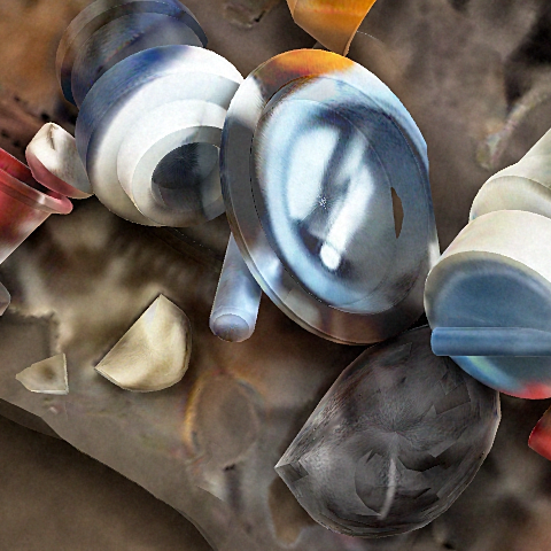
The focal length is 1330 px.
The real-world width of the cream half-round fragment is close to 3.9cm.
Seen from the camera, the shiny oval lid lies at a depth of 51.0cm.
